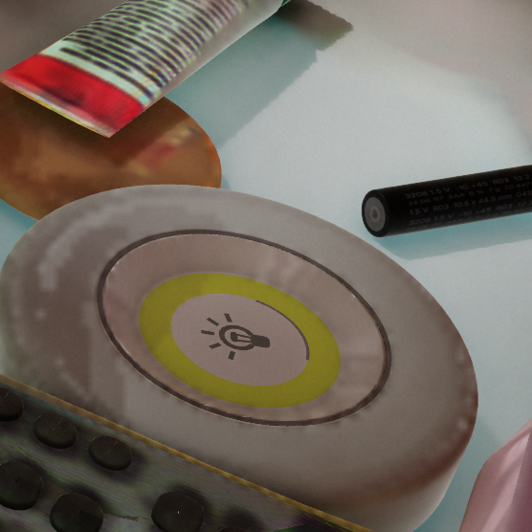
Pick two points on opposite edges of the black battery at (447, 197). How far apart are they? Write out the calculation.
Real size ≈ 1.0 cm
Opposite edges: (444, 178), (452, 225)
Apparent size = √((452 - 444)² + (225 - 178)²) = 48 px
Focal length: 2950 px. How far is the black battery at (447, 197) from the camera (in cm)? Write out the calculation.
Depth = focal length · real size / apparent size = 2950 · 1.0 / 48 = 61.5 cm
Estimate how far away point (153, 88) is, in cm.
61.5
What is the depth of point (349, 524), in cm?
49.4
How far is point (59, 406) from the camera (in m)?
0.498
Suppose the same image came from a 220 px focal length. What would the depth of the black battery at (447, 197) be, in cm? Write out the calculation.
Depth = focal length · real size / apparent size = 220 · 1.0 / 48 = 4.6 cm
